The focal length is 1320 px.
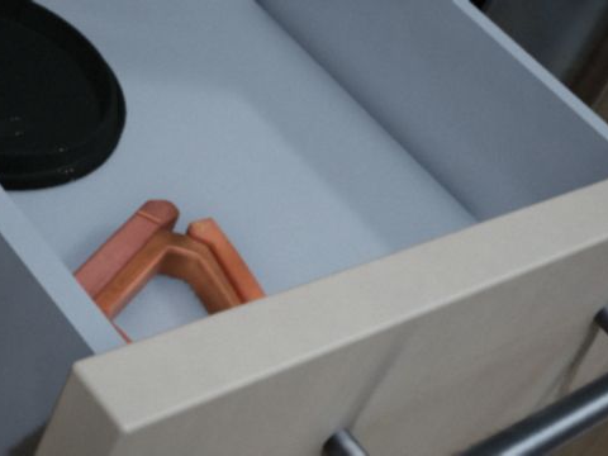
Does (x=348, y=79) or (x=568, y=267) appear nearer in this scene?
(x=568, y=267)

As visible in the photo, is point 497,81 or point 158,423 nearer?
point 158,423

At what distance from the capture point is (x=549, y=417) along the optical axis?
0.365 metres

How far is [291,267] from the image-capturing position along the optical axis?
17.64 inches

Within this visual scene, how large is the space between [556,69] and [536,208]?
0.795 feet

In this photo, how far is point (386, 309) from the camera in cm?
30.6

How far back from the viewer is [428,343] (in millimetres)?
331

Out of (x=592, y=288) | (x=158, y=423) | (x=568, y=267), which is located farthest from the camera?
(x=592, y=288)

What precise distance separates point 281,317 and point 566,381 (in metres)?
0.201

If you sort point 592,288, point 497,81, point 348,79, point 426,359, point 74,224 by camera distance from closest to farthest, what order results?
point 426,359 < point 592,288 < point 74,224 < point 497,81 < point 348,79

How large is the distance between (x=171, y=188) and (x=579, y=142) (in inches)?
5.80

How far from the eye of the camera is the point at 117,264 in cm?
39.4

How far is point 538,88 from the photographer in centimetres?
48.2

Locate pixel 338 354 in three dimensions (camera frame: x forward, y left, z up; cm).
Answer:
(29.4, -0.8, -2.8)

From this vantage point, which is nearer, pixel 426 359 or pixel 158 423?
pixel 158 423

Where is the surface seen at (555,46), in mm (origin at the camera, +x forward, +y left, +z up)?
(591, -113, 82)

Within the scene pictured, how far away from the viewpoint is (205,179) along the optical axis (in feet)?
1.528

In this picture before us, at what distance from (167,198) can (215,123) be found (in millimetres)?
54

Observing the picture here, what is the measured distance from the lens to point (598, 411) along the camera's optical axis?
378mm

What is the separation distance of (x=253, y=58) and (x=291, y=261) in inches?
4.74

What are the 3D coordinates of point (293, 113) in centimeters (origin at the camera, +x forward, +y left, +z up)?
(52.0, 0.4, 4.5)

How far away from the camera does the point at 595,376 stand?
0.488m

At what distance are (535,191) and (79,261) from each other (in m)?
0.178
